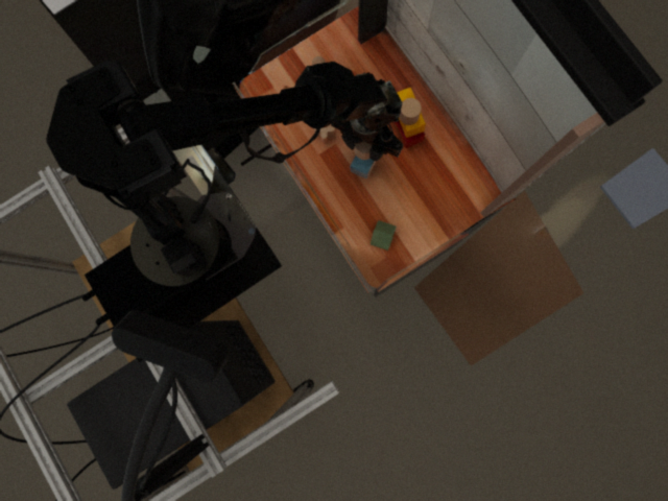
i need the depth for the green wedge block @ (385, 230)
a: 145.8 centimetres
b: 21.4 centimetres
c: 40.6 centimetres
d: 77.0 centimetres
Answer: d: 77.0 centimetres
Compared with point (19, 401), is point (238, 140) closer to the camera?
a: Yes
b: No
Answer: b: No
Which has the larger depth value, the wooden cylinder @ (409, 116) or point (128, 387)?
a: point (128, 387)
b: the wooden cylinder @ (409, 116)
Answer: a: point (128, 387)
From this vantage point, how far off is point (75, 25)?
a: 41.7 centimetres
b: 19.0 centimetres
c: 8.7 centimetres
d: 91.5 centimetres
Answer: d: 91.5 centimetres
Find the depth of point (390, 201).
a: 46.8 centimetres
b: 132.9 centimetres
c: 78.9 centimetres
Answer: c: 78.9 centimetres
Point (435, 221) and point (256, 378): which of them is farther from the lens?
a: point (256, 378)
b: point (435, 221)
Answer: a: point (256, 378)
